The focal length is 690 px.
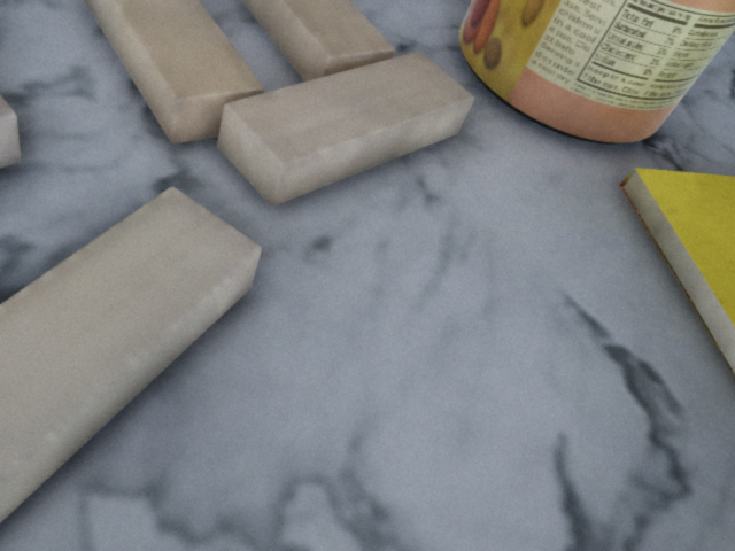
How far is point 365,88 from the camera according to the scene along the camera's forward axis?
0.198 m

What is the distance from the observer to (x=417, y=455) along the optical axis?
14.5 cm

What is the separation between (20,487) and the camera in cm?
11.0

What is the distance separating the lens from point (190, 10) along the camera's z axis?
0.197 metres

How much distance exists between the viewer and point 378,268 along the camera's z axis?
0.176 meters

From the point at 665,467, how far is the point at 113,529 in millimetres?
121

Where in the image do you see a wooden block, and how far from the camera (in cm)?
[30,357], 11.7 cm

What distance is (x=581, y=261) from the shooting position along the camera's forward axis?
7.95 inches

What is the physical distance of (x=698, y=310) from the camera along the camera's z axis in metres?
0.201

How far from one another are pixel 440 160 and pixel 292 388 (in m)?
0.097

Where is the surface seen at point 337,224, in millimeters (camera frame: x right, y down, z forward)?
(-8, -13, 182)

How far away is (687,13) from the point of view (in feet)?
0.676

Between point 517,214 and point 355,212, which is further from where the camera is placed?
point 517,214

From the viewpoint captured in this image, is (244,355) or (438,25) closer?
(244,355)

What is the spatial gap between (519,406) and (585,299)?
46 mm

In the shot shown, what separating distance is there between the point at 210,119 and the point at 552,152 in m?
0.116

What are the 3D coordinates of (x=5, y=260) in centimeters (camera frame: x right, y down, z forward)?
(-7.7, -0.3, 14.5)
